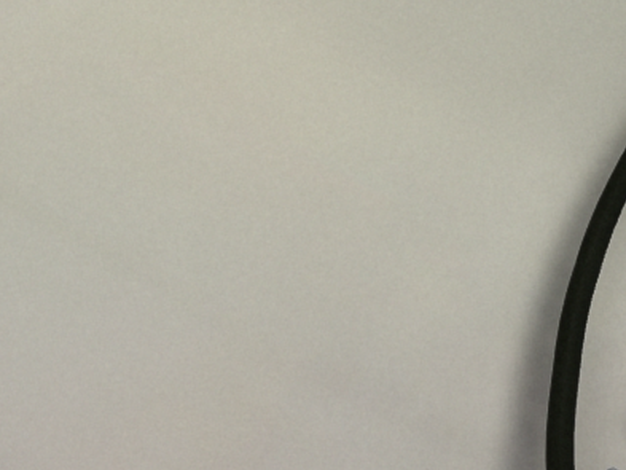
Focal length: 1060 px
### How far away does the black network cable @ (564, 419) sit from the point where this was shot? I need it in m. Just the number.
0.157

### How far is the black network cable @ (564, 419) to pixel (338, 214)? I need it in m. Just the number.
0.054

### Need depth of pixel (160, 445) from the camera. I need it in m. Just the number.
0.169

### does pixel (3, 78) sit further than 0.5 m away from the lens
No

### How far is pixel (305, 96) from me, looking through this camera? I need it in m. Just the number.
0.198

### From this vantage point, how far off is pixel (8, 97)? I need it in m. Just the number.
0.193

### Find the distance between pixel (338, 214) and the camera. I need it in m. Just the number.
0.189

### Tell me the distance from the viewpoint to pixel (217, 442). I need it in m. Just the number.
0.170

